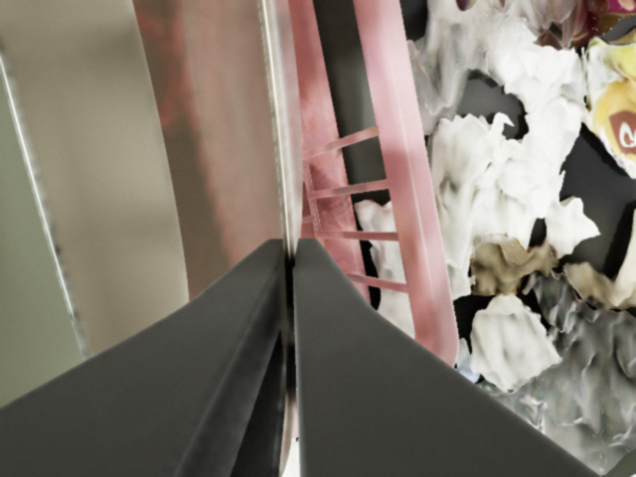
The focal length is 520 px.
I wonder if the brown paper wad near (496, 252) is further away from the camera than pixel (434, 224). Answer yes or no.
Yes
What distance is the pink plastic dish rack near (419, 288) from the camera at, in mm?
231 millimeters
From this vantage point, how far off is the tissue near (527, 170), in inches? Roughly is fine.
14 inches
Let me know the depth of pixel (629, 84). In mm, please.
368 millimeters
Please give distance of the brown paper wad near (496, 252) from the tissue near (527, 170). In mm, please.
58 millimeters
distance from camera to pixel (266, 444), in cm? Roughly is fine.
7 centimeters
